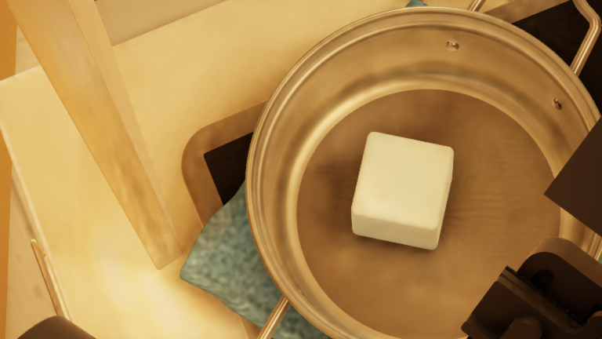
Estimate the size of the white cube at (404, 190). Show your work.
Physical size ≈ 2.6 cm
Edges: (357, 181), (447, 199)
Size in pixels = √((447 - 357)² + (199 - 181)²) = 92 px
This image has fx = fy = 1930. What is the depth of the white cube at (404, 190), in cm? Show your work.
Depth = focal length · physical size / size in pixels = 1930 · 2.6 / 92 = 54.5 cm
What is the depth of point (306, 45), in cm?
58.0
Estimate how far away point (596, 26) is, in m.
0.54
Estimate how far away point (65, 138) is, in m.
0.57
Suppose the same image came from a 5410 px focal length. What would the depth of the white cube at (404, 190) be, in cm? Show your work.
Depth = focal length · physical size / size in pixels = 5410 · 2.6 / 92 = 152.9 cm
